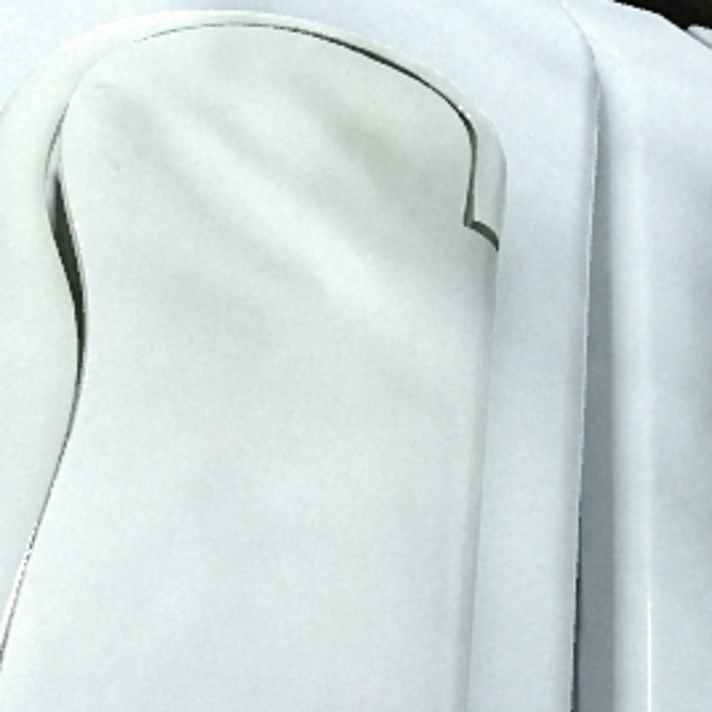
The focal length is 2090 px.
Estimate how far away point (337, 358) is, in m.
0.508
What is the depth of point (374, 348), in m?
0.515
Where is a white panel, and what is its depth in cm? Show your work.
Location: (337, 438)
Edges: (29, 556), (471, 624)
Size in pixels = √((471 − 29)² + (624 − 556)²) = 447 px
Real size ≈ 10.2 cm
Depth = focal length × real size / size in pixels = 2090 × 10.2 / 447 = 47.7 cm
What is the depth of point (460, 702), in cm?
46.9
